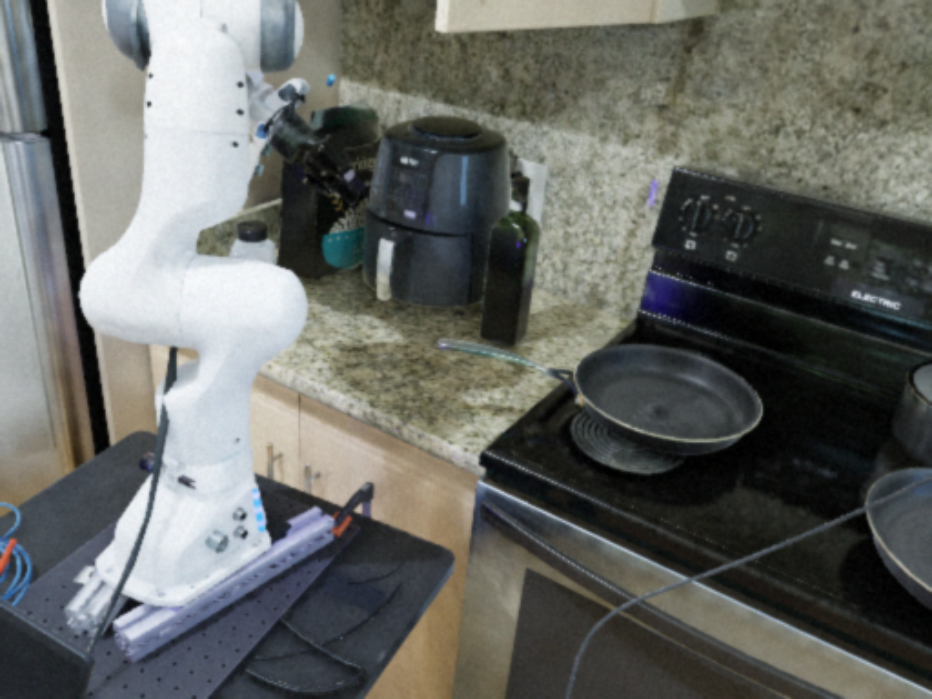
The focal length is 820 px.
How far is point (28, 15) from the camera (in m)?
1.262
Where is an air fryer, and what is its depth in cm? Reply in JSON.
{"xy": [452, 195], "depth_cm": 151.4}
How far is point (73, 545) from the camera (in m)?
1.145
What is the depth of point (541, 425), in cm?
121.7
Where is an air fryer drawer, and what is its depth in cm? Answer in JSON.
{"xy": [443, 273], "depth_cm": 158.6}
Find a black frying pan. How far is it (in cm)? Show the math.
Position in the image: (663, 394)
Opposite edges: (437, 342), (757, 422)
Span in the image = √((757 − 437)² + (422 − 342)²) = 330 px
Actual span ≈ 48.6 cm
Distance from the camera = focal length × actual span / span in the image = 820 × 48.6 / 330 = 120.8 cm
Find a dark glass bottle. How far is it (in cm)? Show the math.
Position in the image: (514, 295)
Opposite edges: (499, 343), (519, 202)
Span in the image = √((519 − 499)² + (343 − 202)²) = 142 px
Actual span ≈ 26.6 cm
Distance from the camera = focal length × actual span / span in the image = 820 × 26.6 / 142 = 153.6 cm
